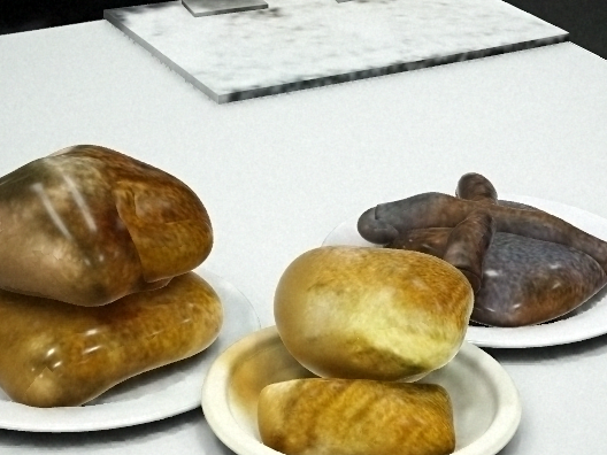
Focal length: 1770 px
How distant is the surface at (118, 159) from the golden bread roll seen at (370, 323)?
(A) 12.4 inches
(B) 3.5 inches
(C) 6.5 inches
Answer: C
depth of the golden bread roll seen at (370, 323)
(A) 142.8 inches
(B) 31.5 inches
(C) 67.1 inches
Answer: B
How far is the dark brown bread seen at (521, 263) away from the surface at (335, 283)?
(A) 5.7 inches
(B) 9.4 inches
(C) 2.1 inches
(D) 3.4 inches
Answer: A
How far away from the viewer does the surface at (523, 153) sit?
(A) 15.0 inches
(B) 44.9 inches
(C) 21.6 inches
(D) 31.1 inches
Answer: B
How much distance separates the camera from the dark brown bread seen at (521, 263)?
(A) 64.6 inches
(B) 36.4 inches
Answer: B
From this vantage point, how far off is the surface at (581, 286)?
(A) 36.5 inches
(B) 24.3 inches
Answer: A
Has the surface at (118, 159) got more than 60 inches of space between it and the camera?
(A) No
(B) Yes
Answer: A
